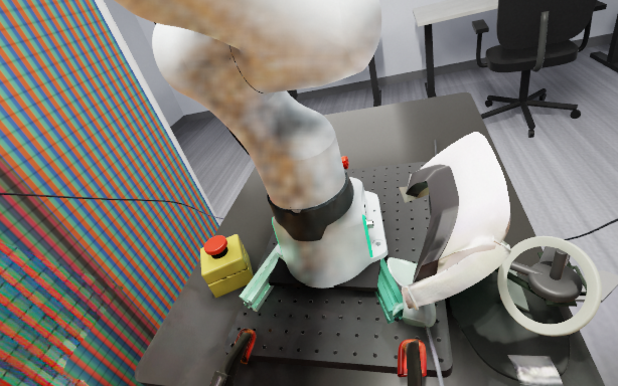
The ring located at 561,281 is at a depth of 0.335 m.
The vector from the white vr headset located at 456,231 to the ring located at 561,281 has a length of 0.144 m.
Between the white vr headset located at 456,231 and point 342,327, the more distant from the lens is point 342,327.
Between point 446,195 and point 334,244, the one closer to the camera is point 446,195.
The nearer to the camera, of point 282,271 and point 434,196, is point 434,196.
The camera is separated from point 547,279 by 0.340 m.
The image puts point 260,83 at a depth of 0.331 m.
